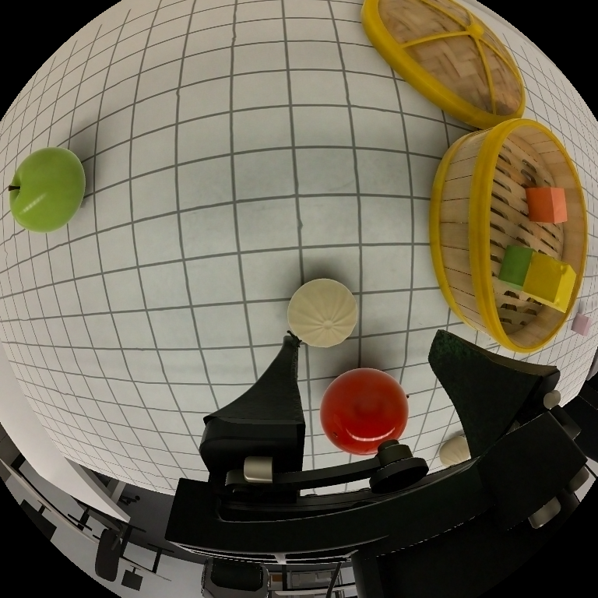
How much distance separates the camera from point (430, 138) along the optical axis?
0.156 meters

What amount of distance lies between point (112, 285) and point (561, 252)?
50.4 cm

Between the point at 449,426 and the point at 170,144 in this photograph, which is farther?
the point at 449,426

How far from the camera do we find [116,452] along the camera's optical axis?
0.814 feet

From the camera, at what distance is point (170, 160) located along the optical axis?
152mm

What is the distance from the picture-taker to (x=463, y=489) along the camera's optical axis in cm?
2.6

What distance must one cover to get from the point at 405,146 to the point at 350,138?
0.049 m

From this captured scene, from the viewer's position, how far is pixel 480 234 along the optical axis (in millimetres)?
120

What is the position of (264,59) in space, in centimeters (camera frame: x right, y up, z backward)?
(-2.9, 20.4, -12.9)

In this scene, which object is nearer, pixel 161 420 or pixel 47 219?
pixel 47 219

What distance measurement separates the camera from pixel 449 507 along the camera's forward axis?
0.075ft

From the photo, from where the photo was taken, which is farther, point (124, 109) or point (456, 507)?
point (124, 109)

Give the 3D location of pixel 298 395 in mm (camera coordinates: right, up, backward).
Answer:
(0, -27, -62)

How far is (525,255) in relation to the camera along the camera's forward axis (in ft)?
0.446

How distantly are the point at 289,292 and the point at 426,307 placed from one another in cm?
12.7

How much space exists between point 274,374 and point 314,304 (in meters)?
0.085

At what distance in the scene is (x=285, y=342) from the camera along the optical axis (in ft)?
0.335
